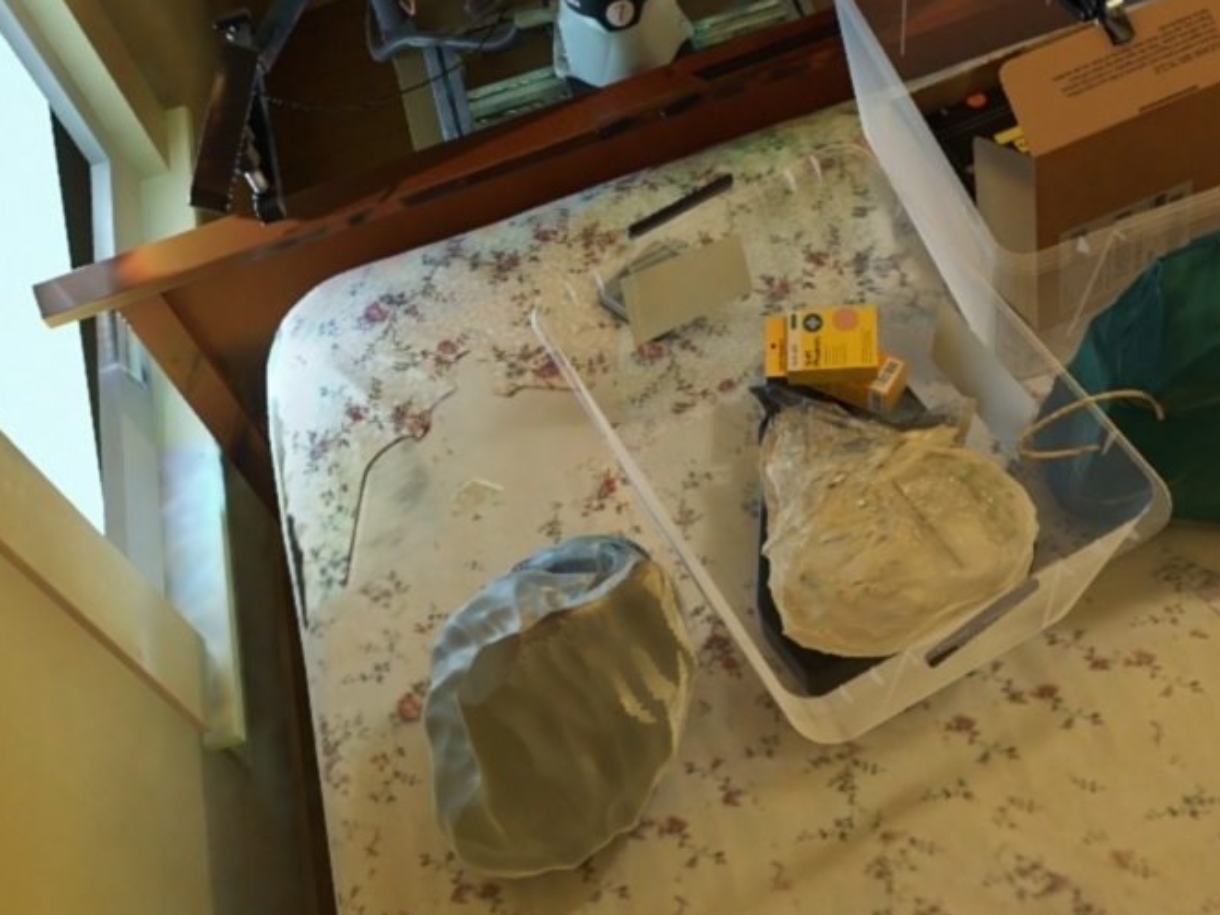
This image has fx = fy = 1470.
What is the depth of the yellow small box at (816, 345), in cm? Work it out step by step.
Actual span ≈ 11.4 cm
Edge pixels: (766, 348), (876, 343)
Span in the image = √((876 − 766)² + (348 − 343)²) = 110 px
Depth = focal length × actual span / span in the image = 1470 × 11.4 / 110 = 152.3 cm
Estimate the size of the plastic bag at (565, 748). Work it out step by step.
Actual span ≈ 30.7 cm
Edge pixels: (541, 548), (579, 863)
Span in the image = √((579 − 541)² + (863 − 548)²) = 317 px
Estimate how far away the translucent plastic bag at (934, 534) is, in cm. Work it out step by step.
Actual span ≈ 24.6 cm
Edge pixels: (784, 625), (1018, 484)
Span in the image = √((1018 − 784)² + (625 − 484)²) = 273 px
Depth = focal length × actual span / span in the image = 1470 × 24.6 / 273 = 132.5 cm
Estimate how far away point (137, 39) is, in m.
2.457
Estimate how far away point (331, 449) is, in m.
1.707
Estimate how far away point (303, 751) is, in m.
2.222
